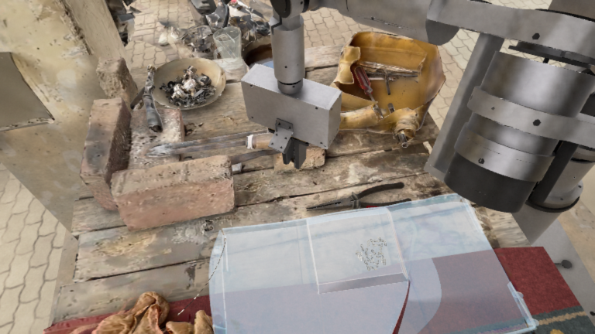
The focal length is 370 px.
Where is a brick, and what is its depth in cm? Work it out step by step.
Pixel: (179, 180)
Edges: (114, 203), (233, 183)
Span in the image = sqrt((233 - 114)**2 + (203 - 183)**2) = 121 px
True span ~ 21.0 cm
Depth = focal length * true span / span in the image = 370 * 21.0 / 121 = 64.2 cm
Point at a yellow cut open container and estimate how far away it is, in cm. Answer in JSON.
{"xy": [405, 51], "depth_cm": 95.0}
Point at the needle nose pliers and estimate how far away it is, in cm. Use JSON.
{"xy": [335, 204], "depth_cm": 72.4}
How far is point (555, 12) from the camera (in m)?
0.229
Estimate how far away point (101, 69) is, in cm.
86.0
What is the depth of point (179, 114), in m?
0.833
